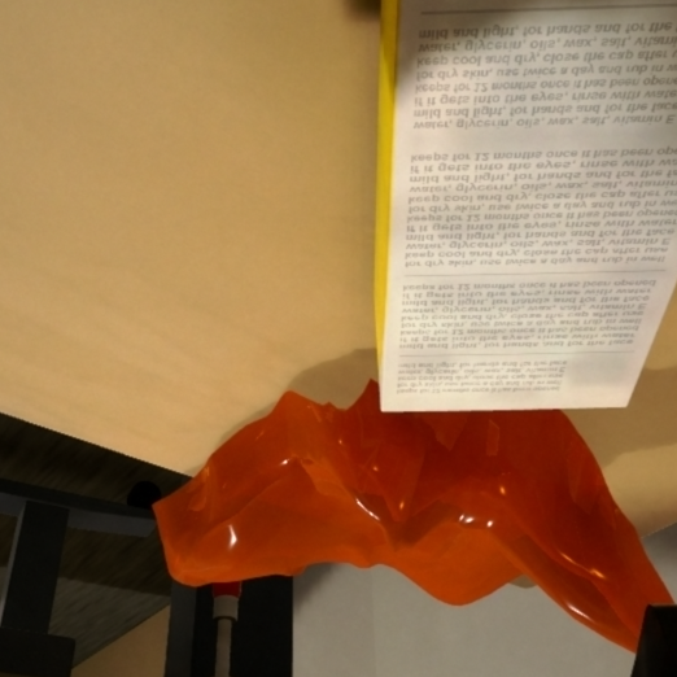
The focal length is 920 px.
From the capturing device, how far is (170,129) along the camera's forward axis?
175 mm

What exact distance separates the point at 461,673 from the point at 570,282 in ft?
4.448

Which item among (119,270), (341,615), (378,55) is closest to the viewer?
(378,55)

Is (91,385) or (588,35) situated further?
(91,385)

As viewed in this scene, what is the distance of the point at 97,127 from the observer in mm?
174

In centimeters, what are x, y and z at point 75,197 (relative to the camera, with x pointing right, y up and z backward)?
(-5.4, 2.9, -18.8)

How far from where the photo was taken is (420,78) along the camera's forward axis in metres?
0.128

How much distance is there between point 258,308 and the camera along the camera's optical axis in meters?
0.216

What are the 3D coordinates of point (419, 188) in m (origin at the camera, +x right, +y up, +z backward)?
(0.013, 0.023, -0.144)

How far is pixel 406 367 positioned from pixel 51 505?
1609mm

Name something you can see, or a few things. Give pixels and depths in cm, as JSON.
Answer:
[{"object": "orange plastic bag", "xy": [350, 464], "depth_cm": 21.8}]

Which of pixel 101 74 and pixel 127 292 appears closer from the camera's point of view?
pixel 101 74

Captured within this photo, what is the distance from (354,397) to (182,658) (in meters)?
0.423

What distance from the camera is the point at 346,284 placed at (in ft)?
0.691

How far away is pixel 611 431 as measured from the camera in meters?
0.261

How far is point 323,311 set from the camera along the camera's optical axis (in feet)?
0.715

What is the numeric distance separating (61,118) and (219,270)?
5.0 centimetres

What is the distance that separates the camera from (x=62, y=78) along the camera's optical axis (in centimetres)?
16.5
